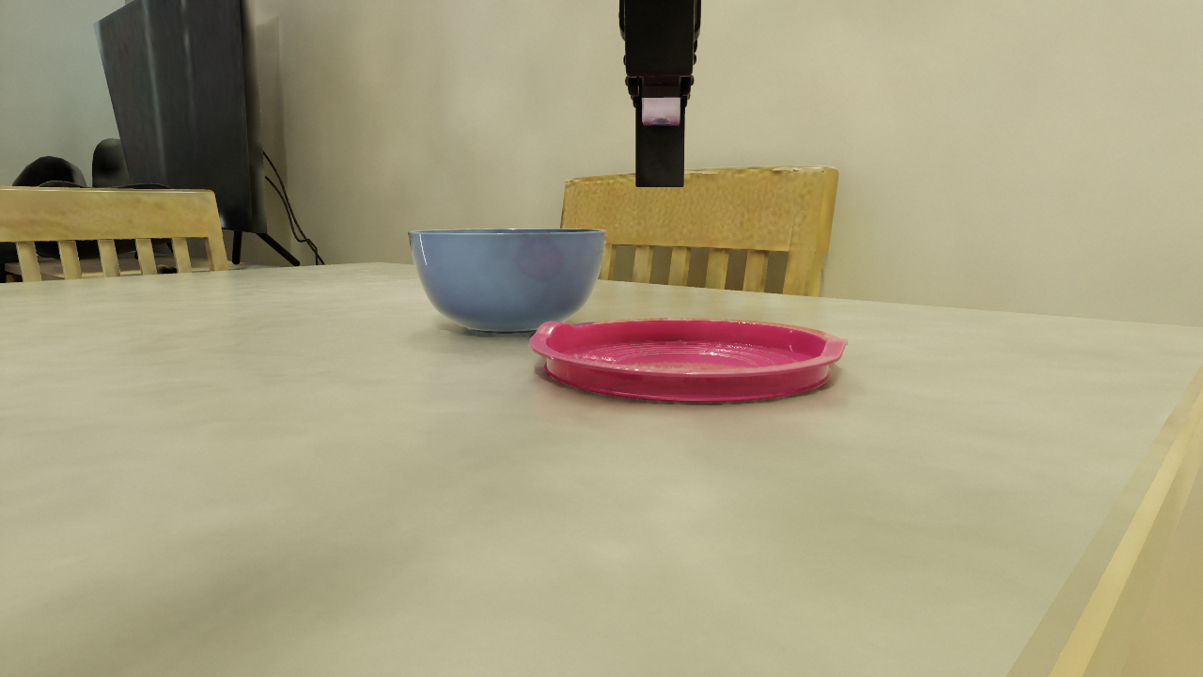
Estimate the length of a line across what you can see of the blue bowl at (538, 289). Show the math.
True span ≈ 12.7 cm
Edge pixels: (420, 281), (596, 281)
Span in the image = 596 - 420 = 176 px
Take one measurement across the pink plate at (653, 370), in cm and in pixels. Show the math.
True span ≈ 14.2 cm
Edge pixels: (546, 360), (839, 360)
Span in the image = 839 - 546 = 293 px
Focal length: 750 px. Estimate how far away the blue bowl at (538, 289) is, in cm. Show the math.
Distance from the camera = focal length × true span / span in the image = 750 × 12.7 / 176 = 54.1 cm
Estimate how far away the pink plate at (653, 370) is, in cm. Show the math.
Distance from the camera = focal length × true span / span in the image = 750 × 14.2 / 293 = 36.3 cm
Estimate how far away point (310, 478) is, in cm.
25.2
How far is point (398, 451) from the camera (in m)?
0.280
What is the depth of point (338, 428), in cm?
31.1
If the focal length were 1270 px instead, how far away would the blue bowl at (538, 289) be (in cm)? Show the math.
Distance from the camera = focal length × true span / span in the image = 1270 × 12.7 / 176 = 91.6 cm
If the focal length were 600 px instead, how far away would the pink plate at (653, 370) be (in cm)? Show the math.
Distance from the camera = focal length × true span / span in the image = 600 × 14.2 / 293 = 29.1 cm
